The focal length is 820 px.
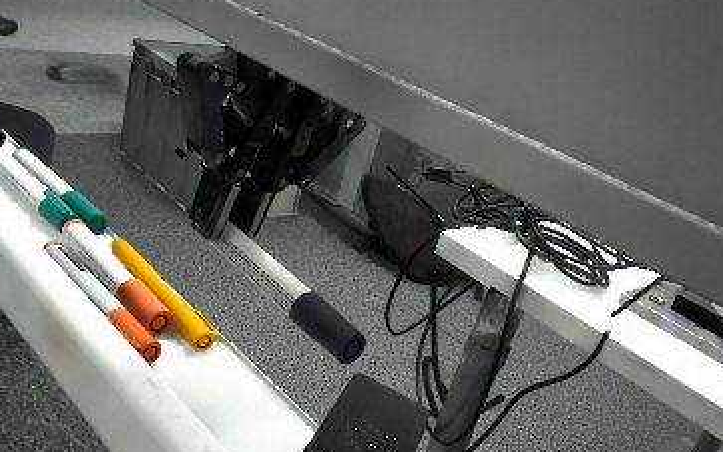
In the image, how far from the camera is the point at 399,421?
1.459 feet

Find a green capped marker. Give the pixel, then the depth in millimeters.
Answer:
(8, 164), 658 millimeters

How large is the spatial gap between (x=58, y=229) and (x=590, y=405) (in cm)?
182.4

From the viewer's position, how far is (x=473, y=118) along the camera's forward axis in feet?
0.86

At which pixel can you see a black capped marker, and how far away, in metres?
(251,261), 0.447 metres

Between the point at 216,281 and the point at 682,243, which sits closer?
the point at 682,243

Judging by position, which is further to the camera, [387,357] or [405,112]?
[387,357]

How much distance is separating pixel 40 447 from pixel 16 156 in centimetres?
97.4

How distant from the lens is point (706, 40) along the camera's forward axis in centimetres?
21.3

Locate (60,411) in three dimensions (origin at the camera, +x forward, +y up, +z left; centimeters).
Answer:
(158.6, -36.7, 59.6)

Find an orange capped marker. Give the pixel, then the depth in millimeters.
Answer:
[88, 249], 563 millimeters

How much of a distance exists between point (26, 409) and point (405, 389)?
87.5cm

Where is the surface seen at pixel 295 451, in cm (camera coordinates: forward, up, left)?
(44.6, -12.4, 3.6)

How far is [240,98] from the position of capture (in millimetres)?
440

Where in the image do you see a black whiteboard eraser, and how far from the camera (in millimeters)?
(373, 427), 422 millimeters

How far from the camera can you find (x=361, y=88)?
0.30 m

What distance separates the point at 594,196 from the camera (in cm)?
23.6

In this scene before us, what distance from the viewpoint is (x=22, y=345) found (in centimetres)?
174.6

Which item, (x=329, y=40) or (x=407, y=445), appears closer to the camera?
(x=329, y=40)

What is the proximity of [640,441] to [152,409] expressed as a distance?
6.175ft

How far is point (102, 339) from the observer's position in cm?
45.7
